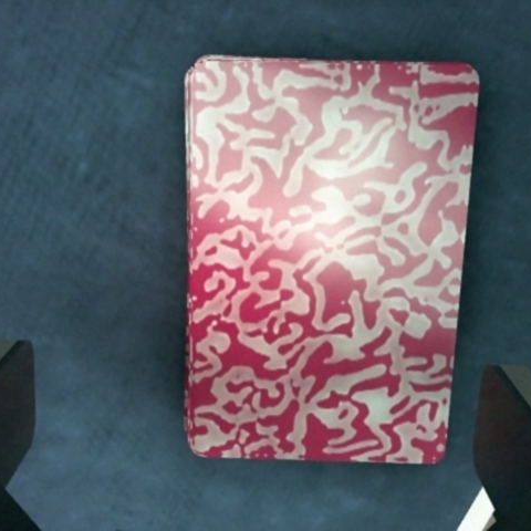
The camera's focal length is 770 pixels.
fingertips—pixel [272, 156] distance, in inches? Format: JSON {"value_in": 1.8}
